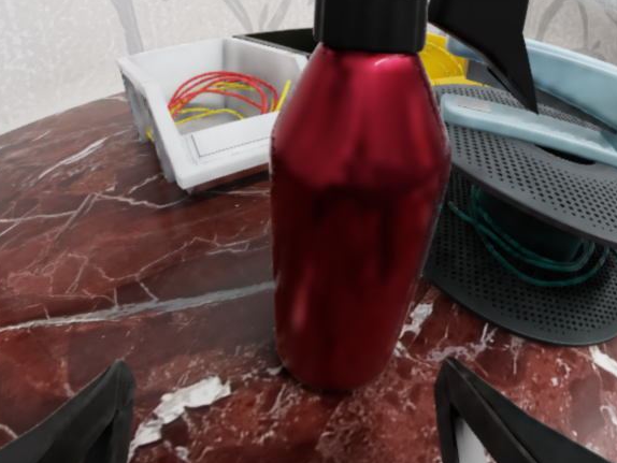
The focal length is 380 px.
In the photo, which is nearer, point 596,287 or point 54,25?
point 596,287

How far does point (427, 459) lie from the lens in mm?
119

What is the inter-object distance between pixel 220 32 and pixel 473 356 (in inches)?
23.35

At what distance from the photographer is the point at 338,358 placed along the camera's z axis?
12.2cm

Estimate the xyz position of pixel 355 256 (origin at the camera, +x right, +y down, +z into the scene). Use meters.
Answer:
(0.012, 0.006, 0.093)

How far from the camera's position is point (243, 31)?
573 millimetres

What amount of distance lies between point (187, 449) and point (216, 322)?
0.06 metres

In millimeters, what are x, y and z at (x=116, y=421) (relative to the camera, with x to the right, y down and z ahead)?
(-52, 53, 84)

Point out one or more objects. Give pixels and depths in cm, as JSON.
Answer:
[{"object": "red cable", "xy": [264, 106], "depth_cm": 27.2}, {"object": "red bottle", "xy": [378, 170], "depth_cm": 7.9}]

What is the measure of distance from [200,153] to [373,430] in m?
0.18

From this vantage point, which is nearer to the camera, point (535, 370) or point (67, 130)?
point (535, 370)

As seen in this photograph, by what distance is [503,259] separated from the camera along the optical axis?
19.7 centimetres

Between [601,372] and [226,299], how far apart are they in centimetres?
19.8

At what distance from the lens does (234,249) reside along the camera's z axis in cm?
20.8

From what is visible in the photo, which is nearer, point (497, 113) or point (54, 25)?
point (497, 113)

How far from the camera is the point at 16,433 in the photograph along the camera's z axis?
10.8 cm

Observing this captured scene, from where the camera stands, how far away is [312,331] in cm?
11.7

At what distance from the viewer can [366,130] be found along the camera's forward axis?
0.255ft
